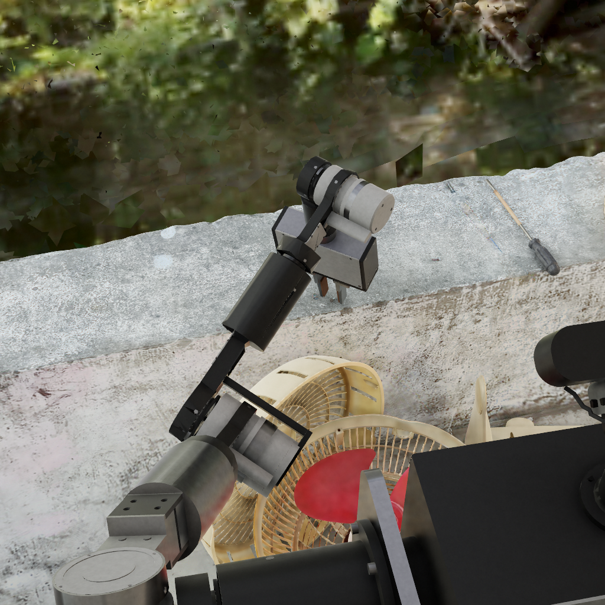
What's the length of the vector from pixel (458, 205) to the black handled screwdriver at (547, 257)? It's about 0.6 feet.
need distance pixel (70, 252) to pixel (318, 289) About 1.3 feet apart.
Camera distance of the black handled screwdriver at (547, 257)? 5.6 feet, roughly.
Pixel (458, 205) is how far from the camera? Pixel (458, 205) sits about 5.9 feet away.
